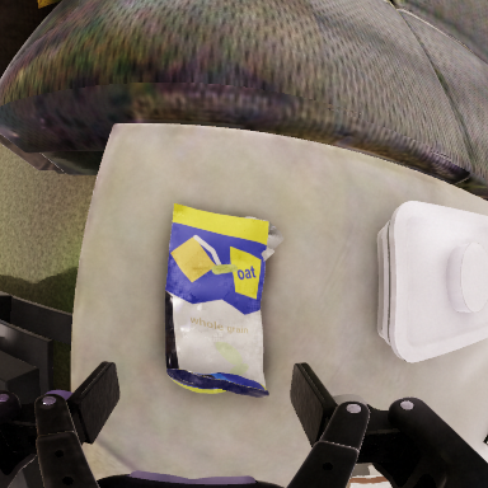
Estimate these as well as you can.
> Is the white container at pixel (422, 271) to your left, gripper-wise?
no
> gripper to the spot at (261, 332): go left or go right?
right
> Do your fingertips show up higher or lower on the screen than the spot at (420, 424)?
higher
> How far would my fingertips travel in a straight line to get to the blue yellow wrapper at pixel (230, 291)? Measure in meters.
0.046
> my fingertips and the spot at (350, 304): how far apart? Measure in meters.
0.108
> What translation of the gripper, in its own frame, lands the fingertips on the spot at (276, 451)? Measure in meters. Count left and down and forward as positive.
-0.050, 0.087, 0.019
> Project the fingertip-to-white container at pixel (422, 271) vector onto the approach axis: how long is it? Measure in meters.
0.008
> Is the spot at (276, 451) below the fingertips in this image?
yes
